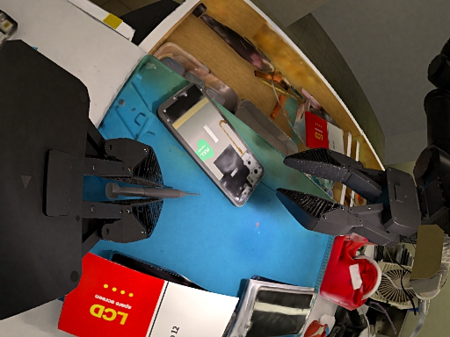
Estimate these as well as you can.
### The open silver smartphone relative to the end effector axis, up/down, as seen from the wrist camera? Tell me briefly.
Target offset 5.5 cm up.

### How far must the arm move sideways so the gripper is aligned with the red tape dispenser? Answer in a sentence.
It comes to 26.9 cm right.

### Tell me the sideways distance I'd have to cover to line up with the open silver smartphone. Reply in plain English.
5.0 cm right to line up with the open silver smartphone.

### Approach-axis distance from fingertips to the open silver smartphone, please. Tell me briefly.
About 6.8 cm, forward only.

